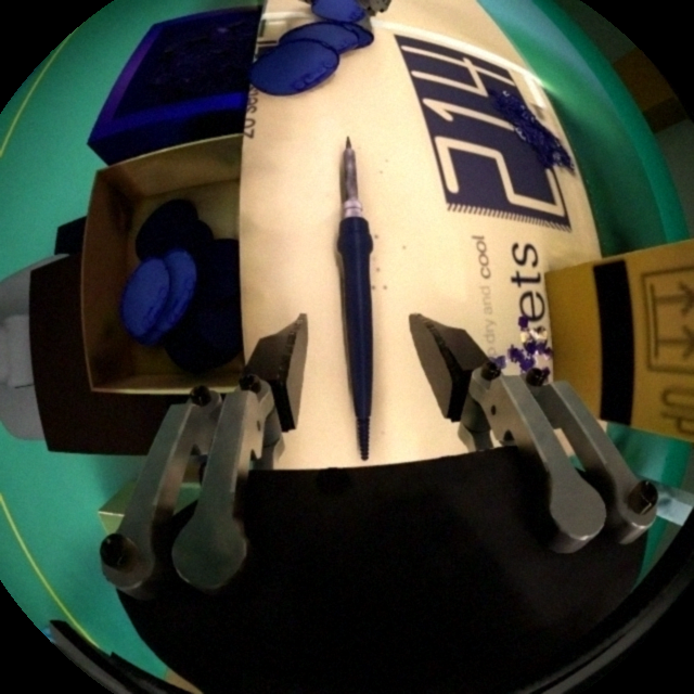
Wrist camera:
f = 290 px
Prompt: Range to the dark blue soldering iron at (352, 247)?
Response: 158 millimeters

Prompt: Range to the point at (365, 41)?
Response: 172 millimeters

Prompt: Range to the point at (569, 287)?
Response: 181 millimeters

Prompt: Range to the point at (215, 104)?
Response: 432 millimeters

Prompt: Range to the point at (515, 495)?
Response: 38 millimeters

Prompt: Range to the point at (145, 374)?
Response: 251 millimeters

